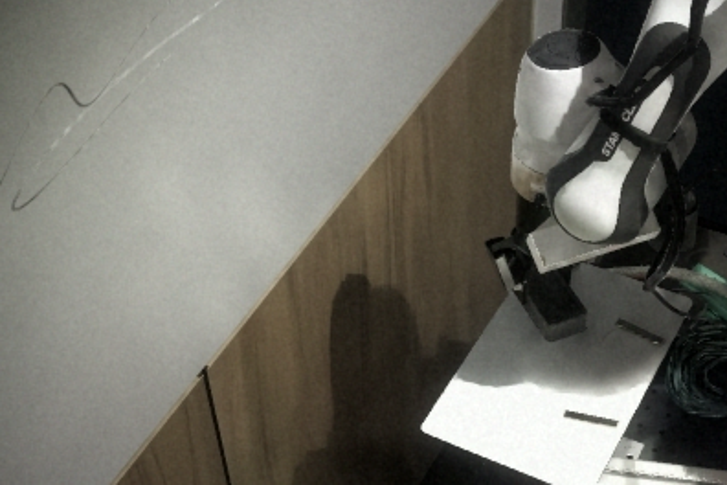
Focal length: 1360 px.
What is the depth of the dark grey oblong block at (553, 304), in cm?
152.7
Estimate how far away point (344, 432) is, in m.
2.049
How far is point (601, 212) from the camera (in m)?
1.215
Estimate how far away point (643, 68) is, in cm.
112.1
